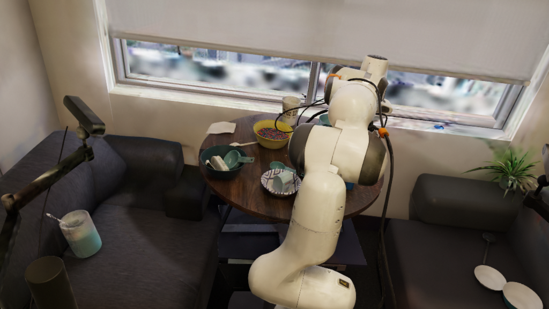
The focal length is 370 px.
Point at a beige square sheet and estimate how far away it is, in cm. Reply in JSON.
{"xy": [228, 126], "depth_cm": 172.8}
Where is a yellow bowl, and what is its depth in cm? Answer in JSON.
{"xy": [265, 124], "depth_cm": 169.3}
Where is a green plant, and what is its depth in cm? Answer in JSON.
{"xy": [505, 184], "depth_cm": 228.6}
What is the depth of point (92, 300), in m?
1.666
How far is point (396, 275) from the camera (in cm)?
205.5
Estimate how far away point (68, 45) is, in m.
2.179
